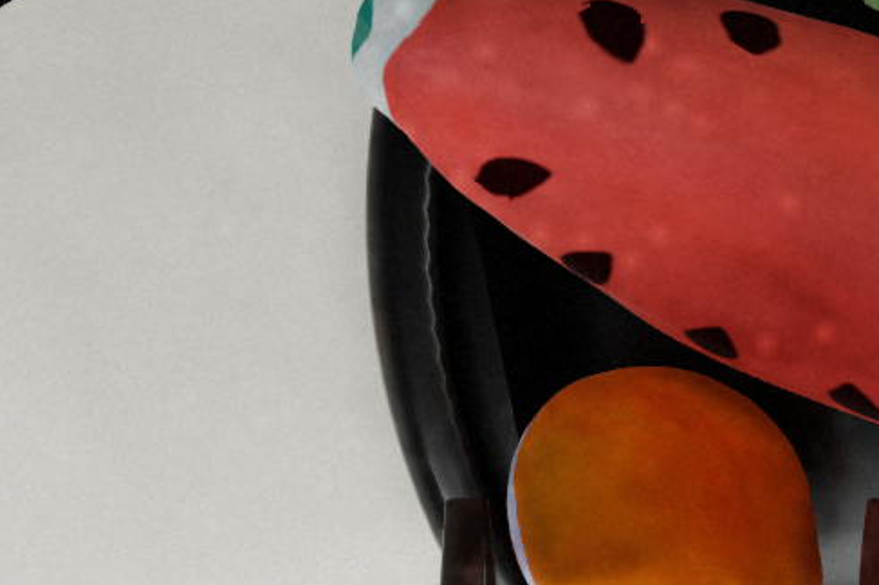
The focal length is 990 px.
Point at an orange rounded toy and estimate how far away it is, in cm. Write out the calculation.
Pixel: (625, 562)
Endpoints: (512, 548), (811, 507)
Span in pixels = √((811 − 512)² + (548 − 507)²) = 302 px
True span ≈ 4.9 cm
Depth = focal length × true span / span in pixels = 990 × 4.9 / 302 = 16.1 cm
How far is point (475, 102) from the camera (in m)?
0.14
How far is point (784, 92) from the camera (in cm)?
13.3
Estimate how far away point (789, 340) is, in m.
0.14
